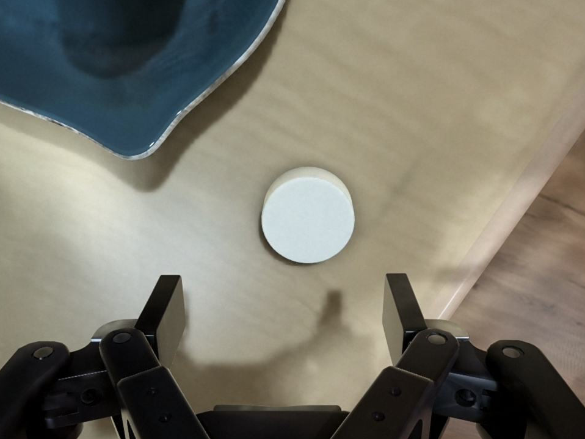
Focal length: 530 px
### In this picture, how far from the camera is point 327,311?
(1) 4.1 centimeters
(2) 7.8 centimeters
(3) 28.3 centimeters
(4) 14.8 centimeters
(3)

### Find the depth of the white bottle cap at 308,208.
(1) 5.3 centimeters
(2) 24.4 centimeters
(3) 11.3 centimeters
(2)

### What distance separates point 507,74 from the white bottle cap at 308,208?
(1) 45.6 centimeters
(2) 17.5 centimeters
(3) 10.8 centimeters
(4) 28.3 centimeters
(3)

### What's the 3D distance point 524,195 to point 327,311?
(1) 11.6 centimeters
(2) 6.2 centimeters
(1)

